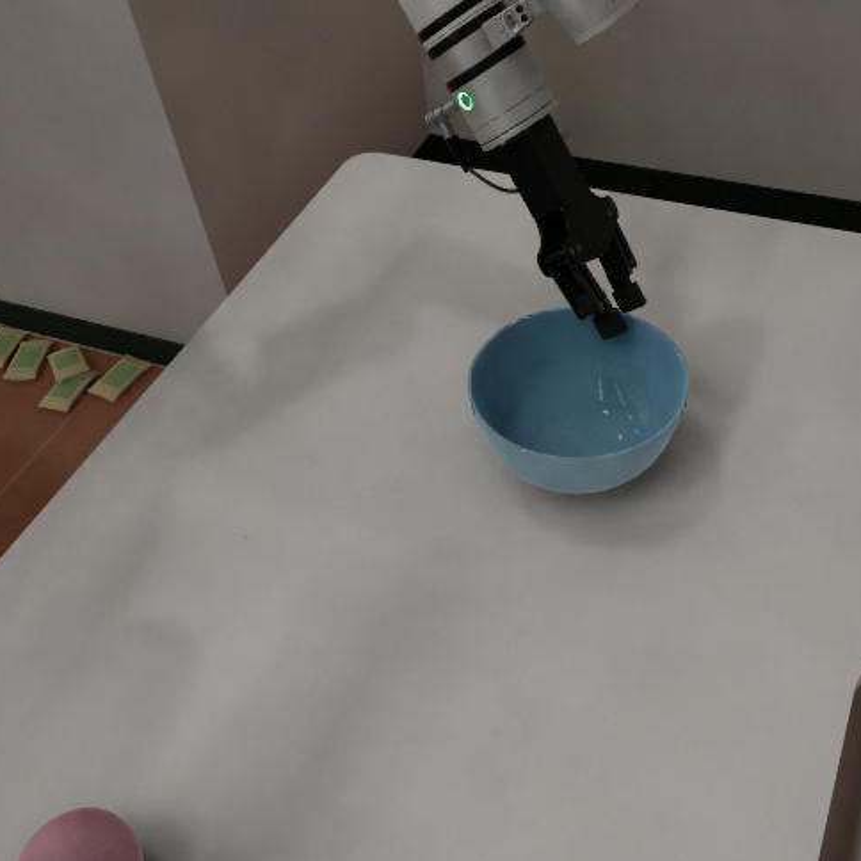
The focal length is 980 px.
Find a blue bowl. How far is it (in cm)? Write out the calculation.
Pixel: (607, 426)
Edges: (470, 399), (686, 399)
Size in pixels = 686 − 470 = 216 px
Real size ≈ 14.8 cm
Distance from the camera = focal length × real size / size in pixels = 980 × 14.8 / 216 = 67.1 cm
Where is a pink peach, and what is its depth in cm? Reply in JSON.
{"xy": [86, 851], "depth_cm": 50.1}
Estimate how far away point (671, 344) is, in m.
0.682
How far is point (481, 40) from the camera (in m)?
0.608
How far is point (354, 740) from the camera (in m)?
0.593
